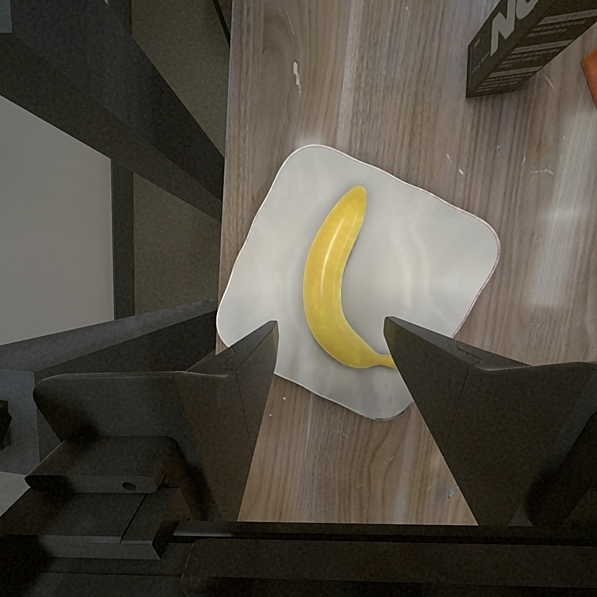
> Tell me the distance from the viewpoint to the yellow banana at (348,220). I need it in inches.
6.7 inches
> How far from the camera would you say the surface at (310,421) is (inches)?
9.1 inches
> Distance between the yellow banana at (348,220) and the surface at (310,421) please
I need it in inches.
8.2 inches
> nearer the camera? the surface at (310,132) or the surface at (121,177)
the surface at (310,132)
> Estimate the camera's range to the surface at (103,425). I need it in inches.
1.7 inches
